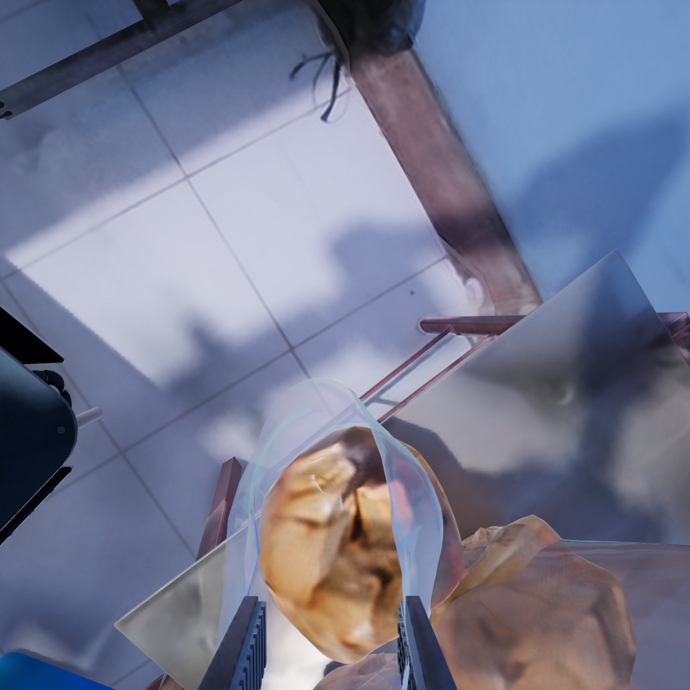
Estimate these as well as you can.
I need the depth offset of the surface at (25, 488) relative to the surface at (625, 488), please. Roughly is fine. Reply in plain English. 25 centimeters farther.
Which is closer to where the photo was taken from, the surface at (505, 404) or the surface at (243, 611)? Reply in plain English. The closer one is the surface at (243, 611).
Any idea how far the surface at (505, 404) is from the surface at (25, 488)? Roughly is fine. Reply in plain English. Roughly 66 centimeters.
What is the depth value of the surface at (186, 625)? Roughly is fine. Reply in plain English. I'd say 30 centimeters.
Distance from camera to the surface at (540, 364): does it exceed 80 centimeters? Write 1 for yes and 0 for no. 0
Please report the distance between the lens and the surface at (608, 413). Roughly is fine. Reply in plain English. Close to 35 centimeters.
